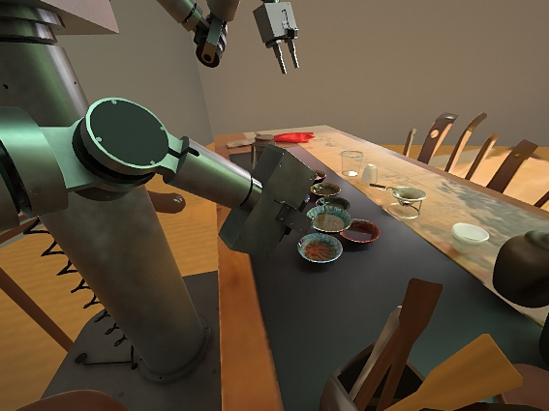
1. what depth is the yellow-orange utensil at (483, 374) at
12.2 centimeters
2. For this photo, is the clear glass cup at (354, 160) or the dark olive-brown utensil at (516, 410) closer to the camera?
The dark olive-brown utensil
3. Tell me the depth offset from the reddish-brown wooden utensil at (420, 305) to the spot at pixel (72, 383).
44.4 centimeters
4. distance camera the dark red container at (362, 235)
45.6 centimeters
